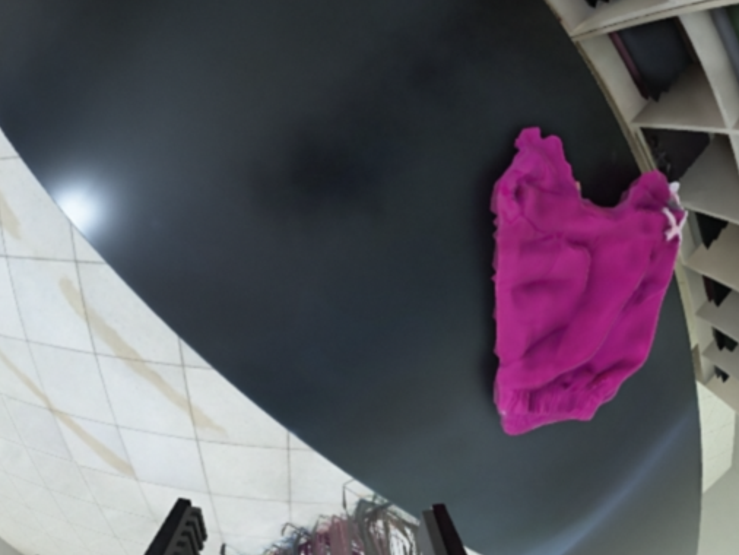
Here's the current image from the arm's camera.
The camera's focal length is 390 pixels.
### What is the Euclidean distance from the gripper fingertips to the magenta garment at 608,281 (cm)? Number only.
24.6

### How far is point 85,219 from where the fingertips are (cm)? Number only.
23.1

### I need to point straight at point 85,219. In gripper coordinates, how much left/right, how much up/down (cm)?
15.8 left; 8.4 up

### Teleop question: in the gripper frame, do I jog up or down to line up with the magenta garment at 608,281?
up

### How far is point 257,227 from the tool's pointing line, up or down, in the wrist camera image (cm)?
7.7 up

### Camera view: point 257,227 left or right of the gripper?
left

